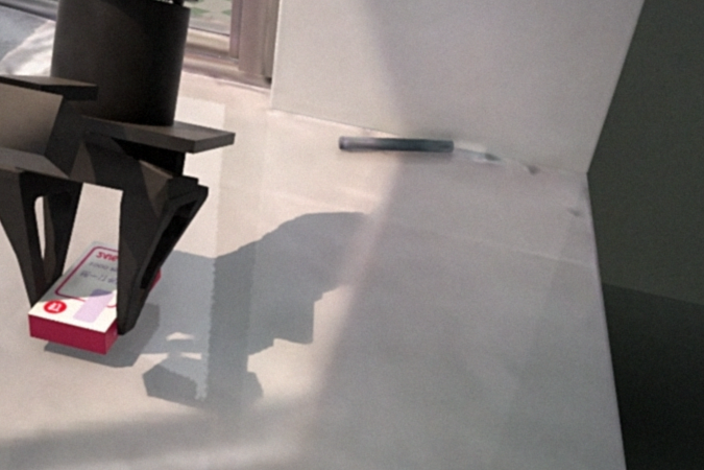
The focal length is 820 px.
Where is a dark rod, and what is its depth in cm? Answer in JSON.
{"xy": [347, 144], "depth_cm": 62.1}
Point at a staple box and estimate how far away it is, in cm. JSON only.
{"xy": [86, 322], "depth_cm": 37.7}
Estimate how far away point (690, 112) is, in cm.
170.3
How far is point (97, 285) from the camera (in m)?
0.40
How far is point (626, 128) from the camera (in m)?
1.75
